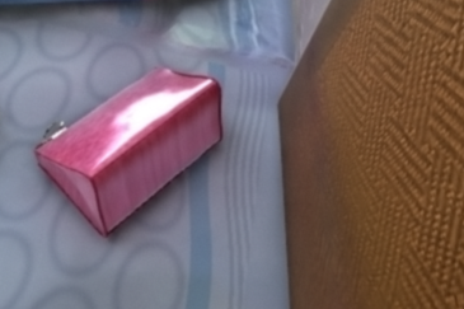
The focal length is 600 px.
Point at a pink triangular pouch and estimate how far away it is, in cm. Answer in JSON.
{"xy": [144, 155], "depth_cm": 31.5}
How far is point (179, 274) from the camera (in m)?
0.324
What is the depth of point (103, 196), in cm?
30.5
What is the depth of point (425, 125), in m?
0.206
